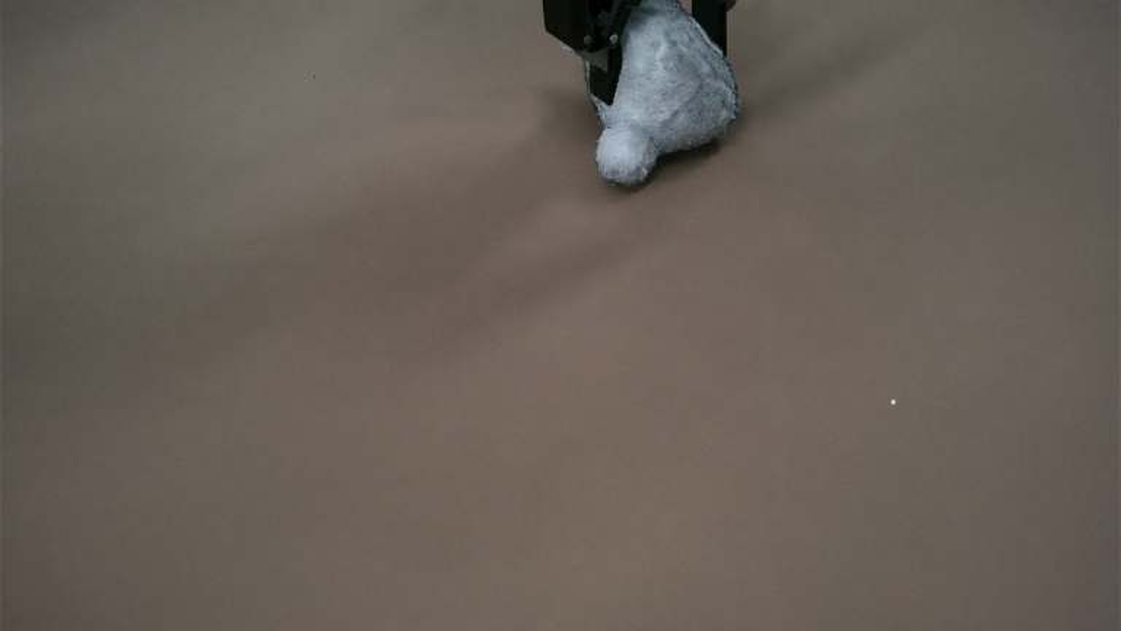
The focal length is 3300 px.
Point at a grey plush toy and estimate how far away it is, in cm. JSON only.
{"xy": [659, 66], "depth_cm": 176.0}
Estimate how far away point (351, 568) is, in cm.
153.1
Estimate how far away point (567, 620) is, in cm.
149.9
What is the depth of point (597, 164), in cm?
177.8
